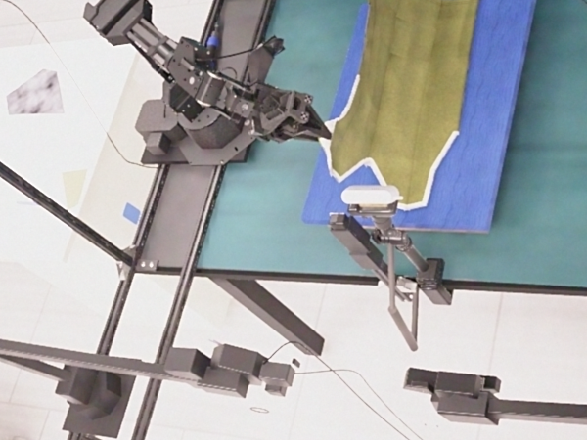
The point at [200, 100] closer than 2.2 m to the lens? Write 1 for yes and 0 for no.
1
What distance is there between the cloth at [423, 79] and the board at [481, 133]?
0.2 m
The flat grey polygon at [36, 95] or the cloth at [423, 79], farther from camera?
The flat grey polygon
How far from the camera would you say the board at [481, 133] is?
1.8 m
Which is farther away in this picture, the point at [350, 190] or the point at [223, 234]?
The point at [223, 234]
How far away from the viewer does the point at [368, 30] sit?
1.7 m
